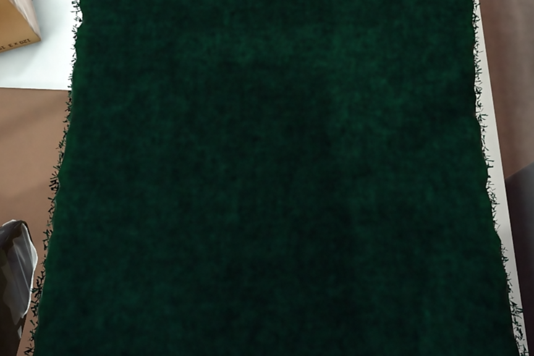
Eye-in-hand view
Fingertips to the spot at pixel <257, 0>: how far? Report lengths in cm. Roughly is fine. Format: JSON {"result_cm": 4}
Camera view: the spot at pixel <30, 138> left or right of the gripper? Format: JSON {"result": "left"}
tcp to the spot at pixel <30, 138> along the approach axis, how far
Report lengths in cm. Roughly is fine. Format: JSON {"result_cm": 6}
